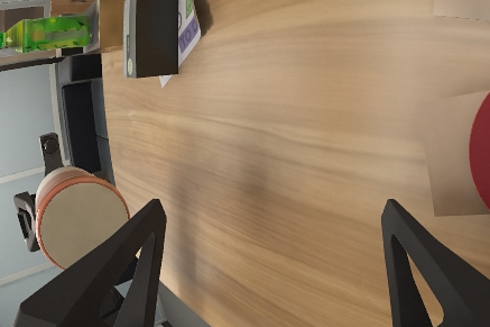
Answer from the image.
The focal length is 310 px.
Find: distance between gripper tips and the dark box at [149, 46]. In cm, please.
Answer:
~39.7 centimetres
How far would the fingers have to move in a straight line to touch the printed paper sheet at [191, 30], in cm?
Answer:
~38.6 centimetres
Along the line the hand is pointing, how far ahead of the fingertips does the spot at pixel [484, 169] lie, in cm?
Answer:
~1.9 centimetres
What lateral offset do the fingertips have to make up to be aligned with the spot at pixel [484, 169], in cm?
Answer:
11.4 centimetres to the right
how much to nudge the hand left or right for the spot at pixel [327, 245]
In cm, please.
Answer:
5.7 centimetres to the right
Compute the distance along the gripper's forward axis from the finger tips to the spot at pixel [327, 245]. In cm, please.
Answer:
~10.5 centimetres
